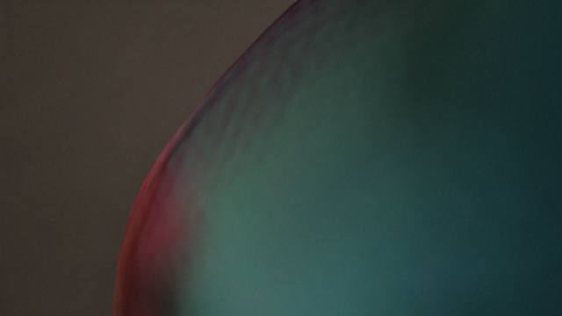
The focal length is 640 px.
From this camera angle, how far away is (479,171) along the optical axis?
48mm

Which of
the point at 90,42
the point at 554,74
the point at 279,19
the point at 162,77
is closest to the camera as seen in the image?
the point at 554,74

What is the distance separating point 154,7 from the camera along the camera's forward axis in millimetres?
190

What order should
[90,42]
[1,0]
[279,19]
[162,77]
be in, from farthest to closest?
[162,77] > [90,42] > [1,0] > [279,19]

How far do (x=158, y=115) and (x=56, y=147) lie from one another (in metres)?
0.037

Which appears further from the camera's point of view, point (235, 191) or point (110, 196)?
point (110, 196)

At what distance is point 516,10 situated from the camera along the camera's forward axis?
0.046 m

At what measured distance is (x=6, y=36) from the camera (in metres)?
0.151

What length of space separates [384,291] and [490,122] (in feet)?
0.054

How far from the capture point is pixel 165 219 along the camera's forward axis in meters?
0.074

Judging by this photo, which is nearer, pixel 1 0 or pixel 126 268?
pixel 126 268

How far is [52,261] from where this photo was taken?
16.0 cm

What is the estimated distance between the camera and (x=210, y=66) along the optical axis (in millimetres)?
210

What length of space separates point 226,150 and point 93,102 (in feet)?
0.379

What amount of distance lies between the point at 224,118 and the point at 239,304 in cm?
2.0

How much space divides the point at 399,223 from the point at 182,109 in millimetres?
154

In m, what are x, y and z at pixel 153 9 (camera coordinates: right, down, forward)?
(-0.038, -0.044, 0.190)

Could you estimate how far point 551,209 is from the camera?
0.160ft

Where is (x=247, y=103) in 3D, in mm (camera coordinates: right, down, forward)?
(-3, -6, 65)

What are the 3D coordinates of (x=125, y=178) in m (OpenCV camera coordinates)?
(-0.044, 0.006, 0.180)

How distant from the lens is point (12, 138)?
0.152 metres

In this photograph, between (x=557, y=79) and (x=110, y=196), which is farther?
(x=110, y=196)

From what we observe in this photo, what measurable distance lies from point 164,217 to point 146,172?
11.5cm
